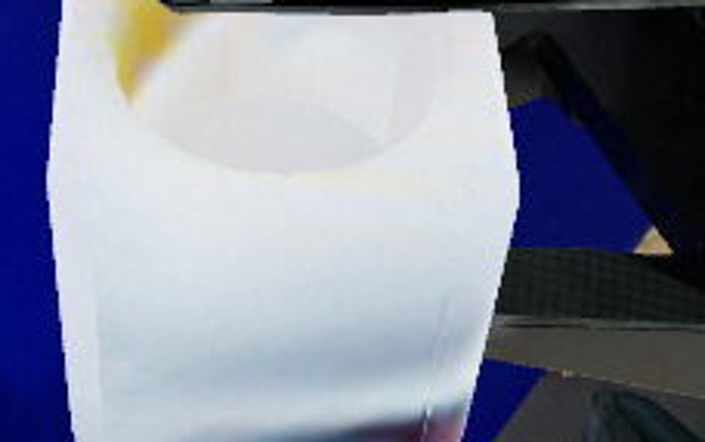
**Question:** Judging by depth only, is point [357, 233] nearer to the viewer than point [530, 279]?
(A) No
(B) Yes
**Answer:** (B) Yes

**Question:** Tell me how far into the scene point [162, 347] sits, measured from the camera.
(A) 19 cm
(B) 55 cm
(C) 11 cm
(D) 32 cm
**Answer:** (C) 11 cm

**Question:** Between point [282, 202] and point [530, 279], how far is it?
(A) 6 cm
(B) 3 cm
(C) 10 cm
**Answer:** (A) 6 cm

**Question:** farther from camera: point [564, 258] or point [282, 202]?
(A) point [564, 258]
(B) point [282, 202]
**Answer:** (A) point [564, 258]

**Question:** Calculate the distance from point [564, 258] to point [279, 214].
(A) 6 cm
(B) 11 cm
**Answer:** (A) 6 cm

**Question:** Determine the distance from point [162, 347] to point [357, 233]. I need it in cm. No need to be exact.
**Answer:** 2 cm.

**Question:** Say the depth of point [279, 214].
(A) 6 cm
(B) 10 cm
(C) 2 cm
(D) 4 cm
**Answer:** (B) 10 cm

